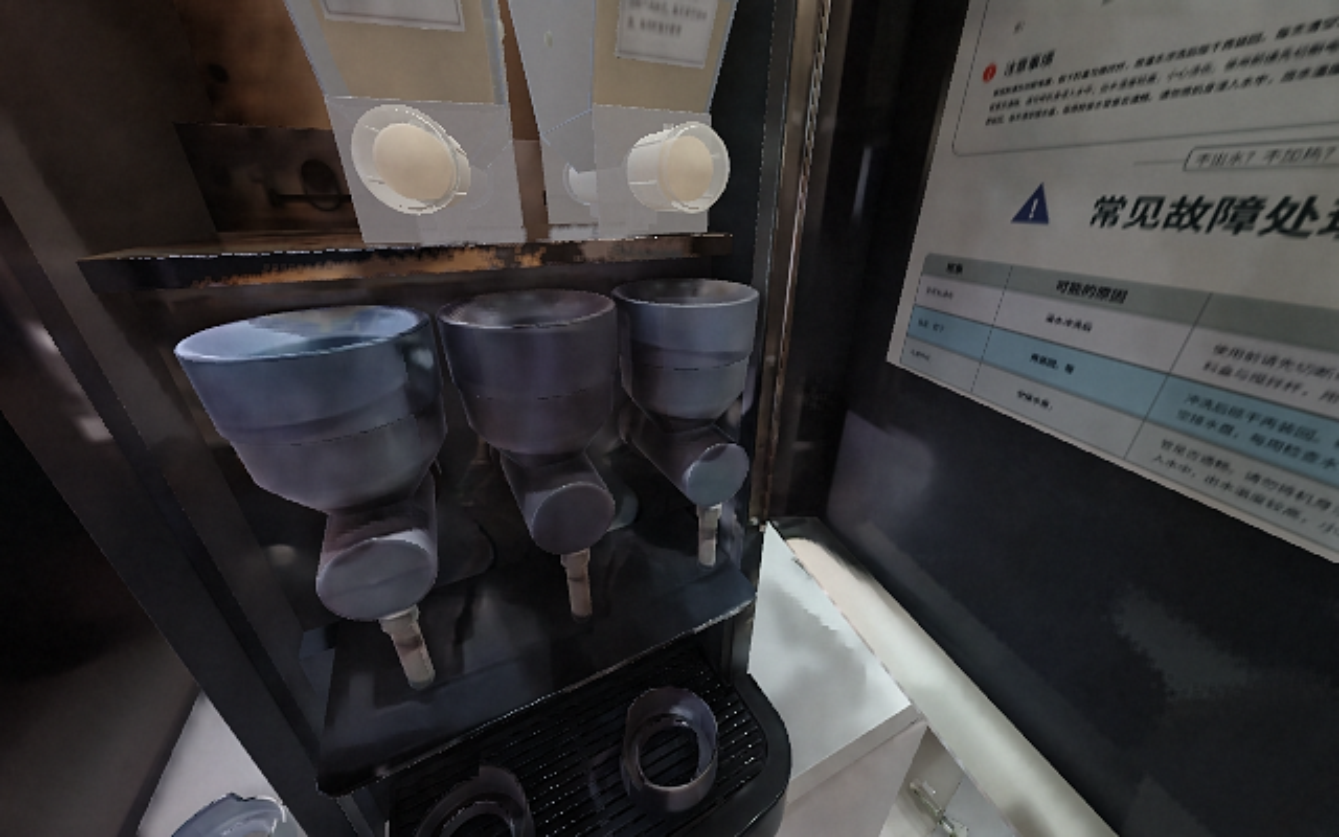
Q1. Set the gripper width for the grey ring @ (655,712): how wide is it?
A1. Approximately 2.8 inches.

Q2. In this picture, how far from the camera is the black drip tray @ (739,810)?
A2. The black drip tray @ (739,810) sits about 12.2 inches away.

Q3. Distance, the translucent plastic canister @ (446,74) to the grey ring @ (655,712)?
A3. Approximately 16.7 inches.

